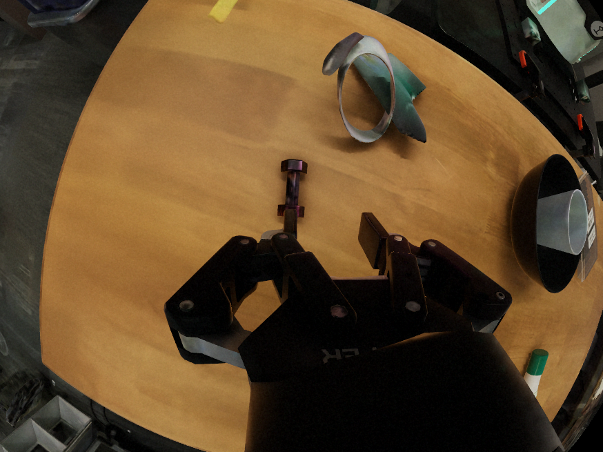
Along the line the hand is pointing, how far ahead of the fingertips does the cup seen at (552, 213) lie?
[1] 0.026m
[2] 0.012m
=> [2]
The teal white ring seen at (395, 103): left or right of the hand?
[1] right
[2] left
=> [1]
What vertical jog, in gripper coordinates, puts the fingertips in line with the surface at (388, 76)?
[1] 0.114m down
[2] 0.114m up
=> [2]
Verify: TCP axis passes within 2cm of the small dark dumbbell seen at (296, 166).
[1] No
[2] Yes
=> [1]
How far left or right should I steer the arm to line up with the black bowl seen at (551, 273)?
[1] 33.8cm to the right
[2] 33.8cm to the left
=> [1]
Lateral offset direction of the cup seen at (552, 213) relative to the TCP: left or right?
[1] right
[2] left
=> [1]
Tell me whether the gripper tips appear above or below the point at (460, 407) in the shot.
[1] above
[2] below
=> [1]
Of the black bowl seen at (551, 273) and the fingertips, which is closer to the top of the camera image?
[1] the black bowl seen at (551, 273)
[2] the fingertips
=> [2]
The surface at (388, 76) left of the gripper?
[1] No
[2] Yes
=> [1]
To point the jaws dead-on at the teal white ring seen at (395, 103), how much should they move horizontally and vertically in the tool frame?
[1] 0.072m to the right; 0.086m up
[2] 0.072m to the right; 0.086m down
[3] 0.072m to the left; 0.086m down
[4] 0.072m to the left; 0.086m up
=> [1]
